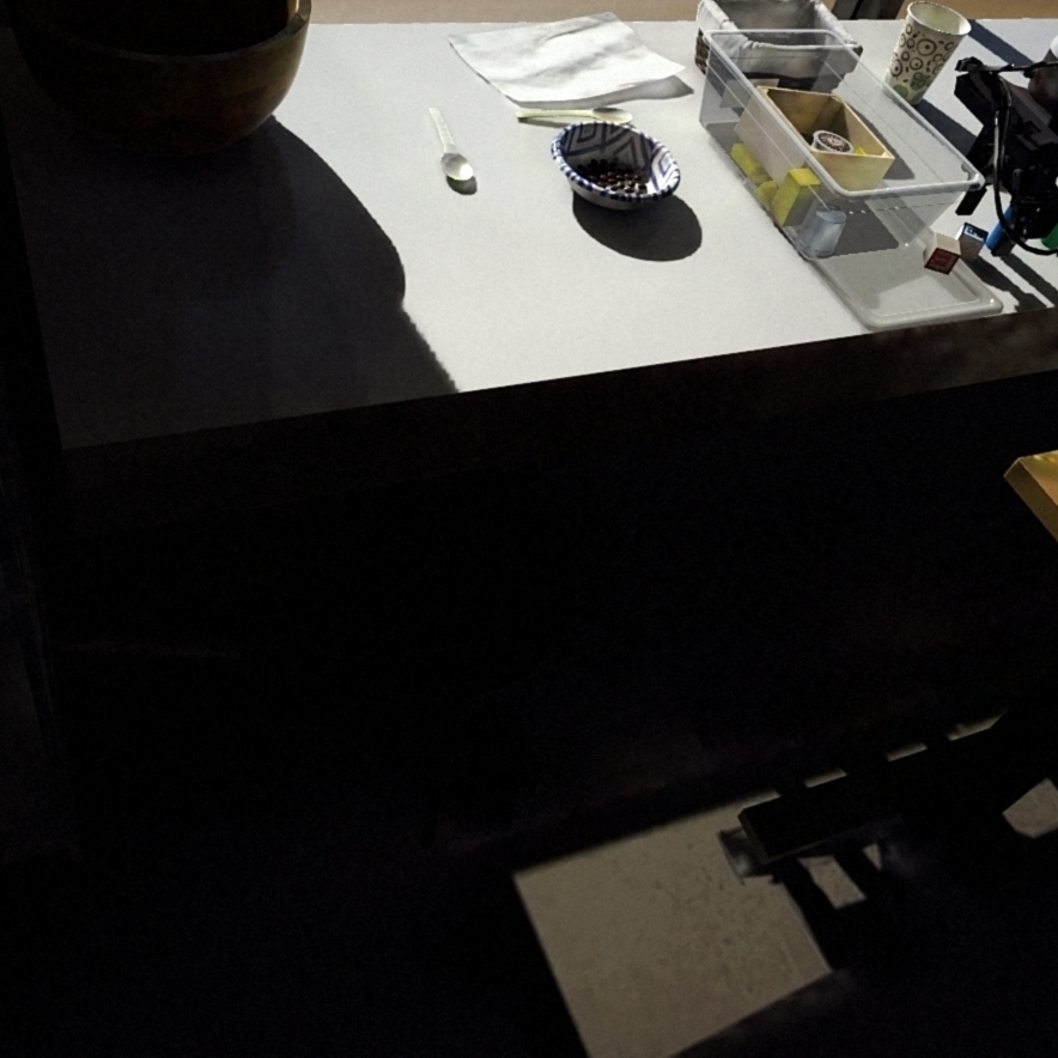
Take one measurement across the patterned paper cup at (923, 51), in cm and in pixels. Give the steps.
Real size ~ 7.4 cm
Edges: (900, 34), (944, 66)
Size in the image = sqrt((944 - 900)**2 + (66 - 34)**2) = 54 px
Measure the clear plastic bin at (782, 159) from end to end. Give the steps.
Real size ~ 35.2 cm
Edges: (707, 29), (916, 239)
Size in the image = sqrt((916 - 707)**2 + (239 - 29)**2) = 296 px
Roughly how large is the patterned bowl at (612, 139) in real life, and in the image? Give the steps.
Real size ~ 14.9 cm
Edges: (553, 138), (673, 192)
Size in the image = sqrt((673 - 553)**2 + (192 - 138)**2) = 132 px
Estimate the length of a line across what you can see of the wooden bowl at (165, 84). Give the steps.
Real size ~ 27.0 cm
Edges: (6, 6), (298, 65)
Size in the image = sqrt((298 - 6)**2 + (65 - 6)**2) = 298 px
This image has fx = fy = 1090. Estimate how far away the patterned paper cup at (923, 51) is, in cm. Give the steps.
Distance from the camera = focal length * real size / size in the image = 1090 * 7.4 / 54 = 149.4 cm
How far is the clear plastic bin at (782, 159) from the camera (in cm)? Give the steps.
Distance from the camera = focal length * real size / size in the image = 1090 * 35.2 / 296 = 129.6 cm
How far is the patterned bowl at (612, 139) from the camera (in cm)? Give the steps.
Distance from the camera = focal length * real size / size in the image = 1090 * 14.9 / 132 = 123.0 cm
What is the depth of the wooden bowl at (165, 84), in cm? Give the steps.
Distance from the camera = focal length * real size / size in the image = 1090 * 27.0 / 298 = 98.8 cm
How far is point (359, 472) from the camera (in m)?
1.018
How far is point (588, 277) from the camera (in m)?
1.134
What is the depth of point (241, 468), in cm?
95.3
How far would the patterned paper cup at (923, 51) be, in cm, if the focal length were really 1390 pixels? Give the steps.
Distance from the camera = focal length * real size / size in the image = 1390 * 7.4 / 54 = 190.5 cm
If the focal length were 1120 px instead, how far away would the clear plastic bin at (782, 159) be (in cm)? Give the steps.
Distance from the camera = focal length * real size / size in the image = 1120 * 35.2 / 296 = 133.2 cm
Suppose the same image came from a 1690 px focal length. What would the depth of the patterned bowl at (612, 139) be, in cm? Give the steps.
Distance from the camera = focal length * real size / size in the image = 1690 * 14.9 / 132 = 190.8 cm
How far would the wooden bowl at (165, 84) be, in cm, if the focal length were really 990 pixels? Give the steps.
Distance from the camera = focal length * real size / size in the image = 990 * 27.0 / 298 = 89.7 cm
